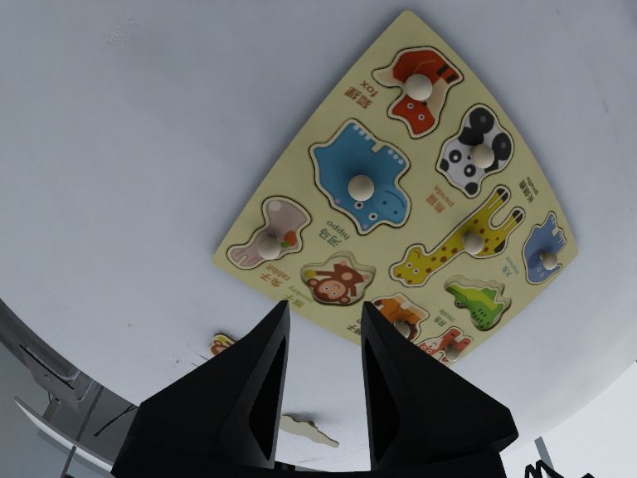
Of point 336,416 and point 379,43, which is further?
point 336,416

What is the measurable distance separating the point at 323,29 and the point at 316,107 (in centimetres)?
4.1

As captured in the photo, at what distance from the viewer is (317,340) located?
20.5cm

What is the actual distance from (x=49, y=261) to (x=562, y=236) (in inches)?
17.46

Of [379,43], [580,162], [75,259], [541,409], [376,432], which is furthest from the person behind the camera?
[541,409]

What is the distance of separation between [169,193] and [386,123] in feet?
0.416

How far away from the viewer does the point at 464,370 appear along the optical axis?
0.234m

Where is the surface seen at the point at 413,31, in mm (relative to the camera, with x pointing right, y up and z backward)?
(45, 98, -100)

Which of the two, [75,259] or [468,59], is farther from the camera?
[75,259]

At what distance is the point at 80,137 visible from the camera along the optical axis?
0.126 m

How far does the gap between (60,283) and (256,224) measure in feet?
0.763

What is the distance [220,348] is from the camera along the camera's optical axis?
0.209 meters

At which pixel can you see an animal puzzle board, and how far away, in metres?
(327,291), 0.176 metres

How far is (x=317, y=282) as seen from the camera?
173mm

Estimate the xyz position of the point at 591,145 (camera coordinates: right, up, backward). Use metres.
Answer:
(0.197, 0.067, -0.122)

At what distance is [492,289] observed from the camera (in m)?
0.177

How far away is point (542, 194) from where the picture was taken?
0.137 metres

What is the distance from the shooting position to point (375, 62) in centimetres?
10.9
